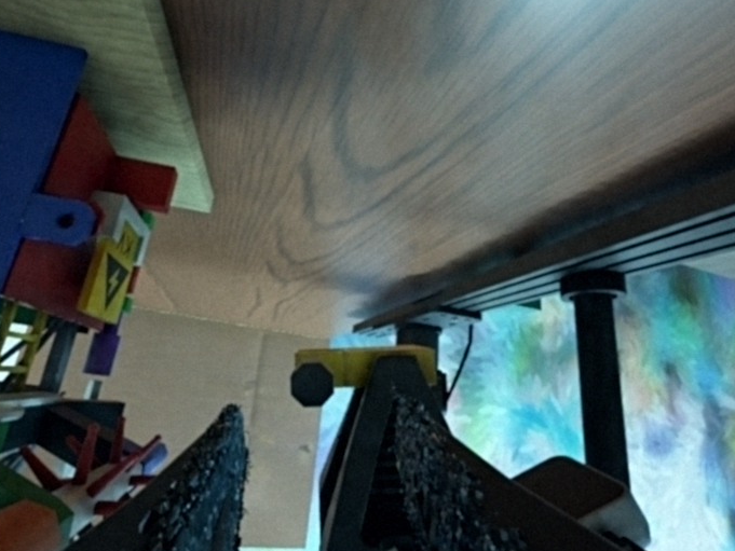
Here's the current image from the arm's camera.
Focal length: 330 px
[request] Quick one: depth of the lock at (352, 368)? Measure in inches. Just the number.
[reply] 5.1
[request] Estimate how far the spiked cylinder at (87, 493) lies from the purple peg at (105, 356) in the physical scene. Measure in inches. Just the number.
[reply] 4.1
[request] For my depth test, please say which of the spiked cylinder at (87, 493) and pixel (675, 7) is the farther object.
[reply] pixel (675, 7)
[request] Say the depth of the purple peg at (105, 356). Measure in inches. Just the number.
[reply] 7.0
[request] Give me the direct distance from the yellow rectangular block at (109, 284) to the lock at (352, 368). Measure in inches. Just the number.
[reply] 5.4
